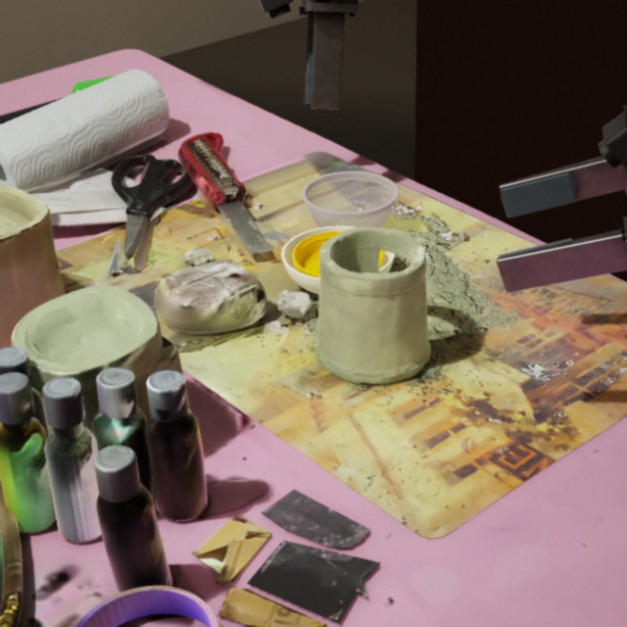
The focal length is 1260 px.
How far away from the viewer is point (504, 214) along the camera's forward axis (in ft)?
7.941

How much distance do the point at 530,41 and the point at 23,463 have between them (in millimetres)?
1717

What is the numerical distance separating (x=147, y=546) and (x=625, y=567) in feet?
0.822

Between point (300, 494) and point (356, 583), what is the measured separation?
3.12 inches

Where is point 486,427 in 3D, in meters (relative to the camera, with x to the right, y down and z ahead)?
(0.106, 0.070, 0.772)

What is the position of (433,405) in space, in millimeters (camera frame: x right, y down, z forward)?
(75, 58, 794)

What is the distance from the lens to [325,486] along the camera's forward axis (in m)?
0.730

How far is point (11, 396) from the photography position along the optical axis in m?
0.655

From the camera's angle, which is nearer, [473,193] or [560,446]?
[560,446]

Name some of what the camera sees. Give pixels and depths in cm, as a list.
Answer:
- grey-green round container (365,326): 79.5 cm
- rounded grey-beige block (216,301): 85.4 cm
- dark bottle (176,504): 69.7 cm
- paper towel roll (85,121): 107.6 cm

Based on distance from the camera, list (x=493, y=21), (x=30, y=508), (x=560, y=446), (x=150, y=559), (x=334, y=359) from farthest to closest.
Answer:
(x=493, y=21)
(x=334, y=359)
(x=560, y=446)
(x=30, y=508)
(x=150, y=559)

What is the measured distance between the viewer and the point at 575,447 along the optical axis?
2.471 ft

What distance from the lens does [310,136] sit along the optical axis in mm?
1162

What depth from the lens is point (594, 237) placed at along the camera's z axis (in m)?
0.698

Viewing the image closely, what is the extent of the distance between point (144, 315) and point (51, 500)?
117mm

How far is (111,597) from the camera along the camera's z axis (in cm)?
62.8

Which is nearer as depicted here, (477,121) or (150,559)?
(150,559)

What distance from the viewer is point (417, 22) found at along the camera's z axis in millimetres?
2427
